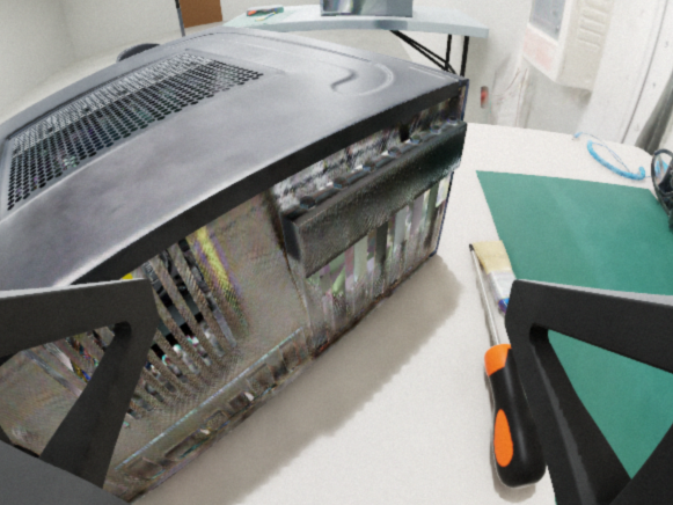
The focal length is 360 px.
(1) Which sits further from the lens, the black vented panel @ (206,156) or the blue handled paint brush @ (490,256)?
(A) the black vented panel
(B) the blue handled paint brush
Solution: B
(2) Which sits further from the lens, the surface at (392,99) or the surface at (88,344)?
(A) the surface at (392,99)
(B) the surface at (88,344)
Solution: A
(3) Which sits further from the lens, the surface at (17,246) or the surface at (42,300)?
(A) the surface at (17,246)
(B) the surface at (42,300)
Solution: A
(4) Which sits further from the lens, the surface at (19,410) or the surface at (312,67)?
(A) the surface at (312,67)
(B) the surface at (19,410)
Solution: A
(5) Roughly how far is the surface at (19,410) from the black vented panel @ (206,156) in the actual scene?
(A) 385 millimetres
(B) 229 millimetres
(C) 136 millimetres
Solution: C
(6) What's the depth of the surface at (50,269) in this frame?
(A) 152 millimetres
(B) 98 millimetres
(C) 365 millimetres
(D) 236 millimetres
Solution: B
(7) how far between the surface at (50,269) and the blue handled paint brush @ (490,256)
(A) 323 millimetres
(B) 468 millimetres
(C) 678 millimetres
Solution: A
